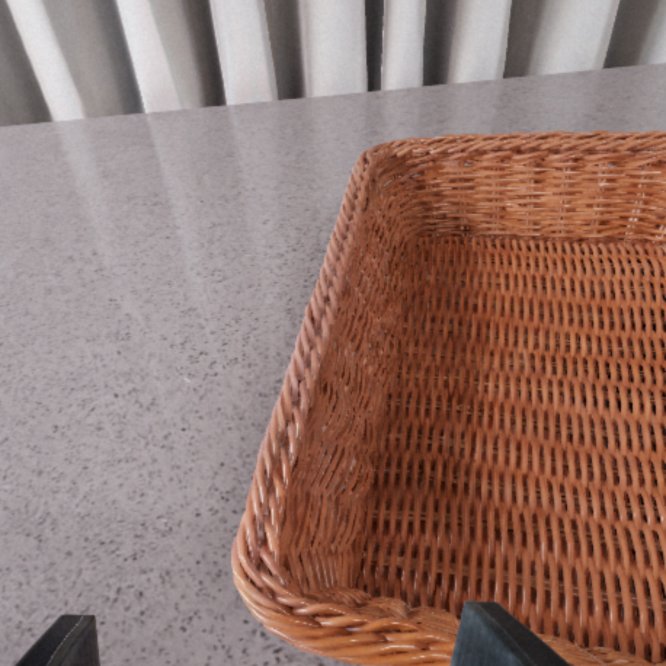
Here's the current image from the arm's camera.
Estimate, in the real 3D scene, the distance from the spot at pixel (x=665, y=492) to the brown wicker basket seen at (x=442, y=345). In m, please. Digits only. 0.127
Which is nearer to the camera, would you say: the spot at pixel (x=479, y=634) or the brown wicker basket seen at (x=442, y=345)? spot at pixel (x=479, y=634)
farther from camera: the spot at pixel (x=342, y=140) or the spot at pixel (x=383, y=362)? spot at pixel (x=342, y=140)
